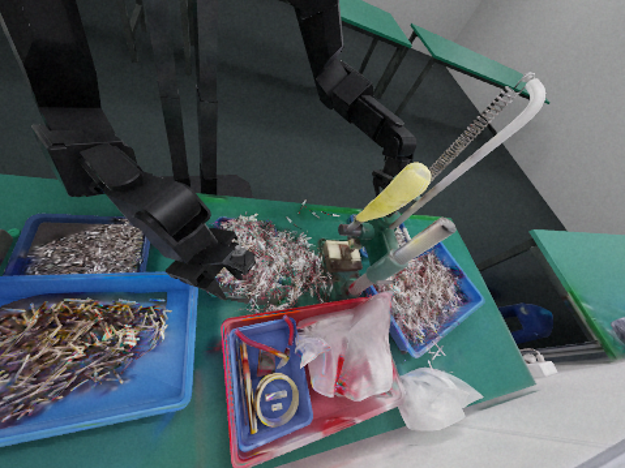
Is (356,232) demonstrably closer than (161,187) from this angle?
No

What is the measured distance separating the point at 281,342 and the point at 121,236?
43.1 centimetres

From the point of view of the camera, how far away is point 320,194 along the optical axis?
193.4cm

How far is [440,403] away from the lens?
0.526 m

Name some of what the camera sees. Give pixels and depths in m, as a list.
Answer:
- red handled pliers (244,338): 0.485 m
- yellow wrapped press lever (390,200): 0.386 m
- translucent plastic bag (329,342): 0.515 m
- green bench press machine (390,263): 0.485 m

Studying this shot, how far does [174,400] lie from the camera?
0.425 meters

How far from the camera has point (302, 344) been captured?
0.475 metres

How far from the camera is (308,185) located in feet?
6.377

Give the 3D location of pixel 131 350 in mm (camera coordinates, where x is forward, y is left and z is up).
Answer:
(472, 346, -225)

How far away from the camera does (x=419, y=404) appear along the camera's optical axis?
535 millimetres

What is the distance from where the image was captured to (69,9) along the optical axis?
37.2cm

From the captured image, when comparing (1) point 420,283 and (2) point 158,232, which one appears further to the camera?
(1) point 420,283

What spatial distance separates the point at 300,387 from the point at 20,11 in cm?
72.7

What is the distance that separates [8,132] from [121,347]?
1.772 m

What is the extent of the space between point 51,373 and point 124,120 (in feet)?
5.923

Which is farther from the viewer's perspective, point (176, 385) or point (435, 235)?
point (176, 385)

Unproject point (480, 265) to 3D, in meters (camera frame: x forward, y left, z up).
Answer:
(1.499, -1.055, -0.200)

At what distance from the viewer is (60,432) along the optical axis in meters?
0.351
